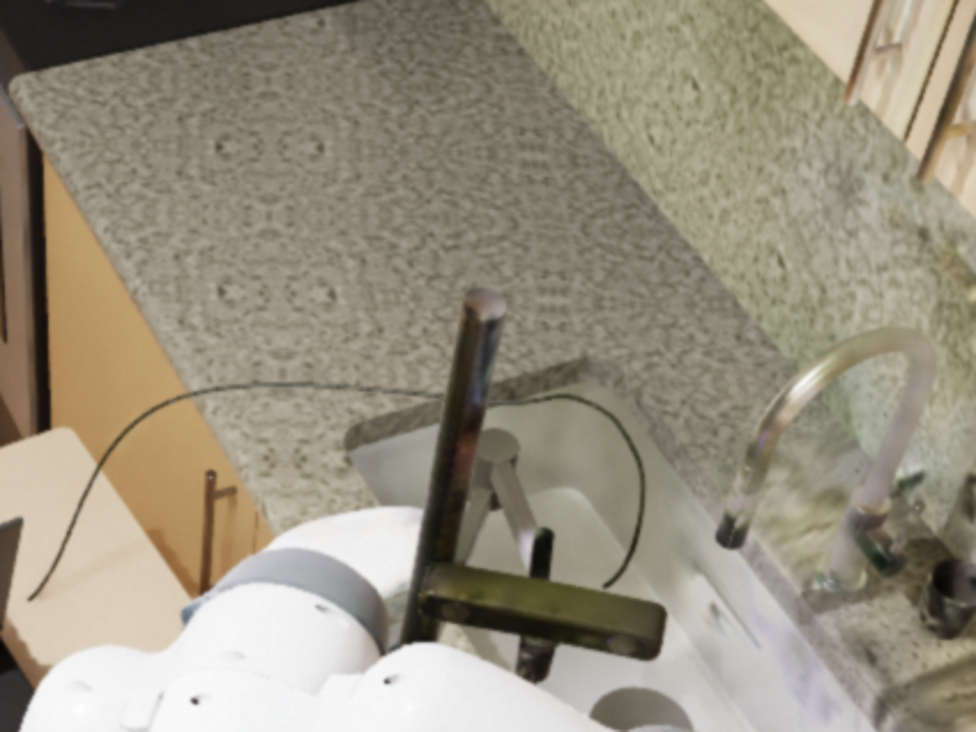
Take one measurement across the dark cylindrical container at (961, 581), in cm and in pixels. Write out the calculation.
Real size: about 7.7 cm
Opposite edges: (926, 632), (972, 564)
Size in pixels = sqrt((972 - 926)^2 + (632 - 564)^2) = 82 px
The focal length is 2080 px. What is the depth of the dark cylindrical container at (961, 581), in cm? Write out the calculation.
Depth = focal length * real size / size in pixels = 2080 * 7.7 / 82 = 195.3 cm
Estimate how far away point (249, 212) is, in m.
2.288
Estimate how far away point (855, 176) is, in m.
2.007
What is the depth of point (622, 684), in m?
2.181
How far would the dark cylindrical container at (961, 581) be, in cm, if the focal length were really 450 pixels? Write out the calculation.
Depth = focal length * real size / size in pixels = 450 * 7.7 / 82 = 42.3 cm
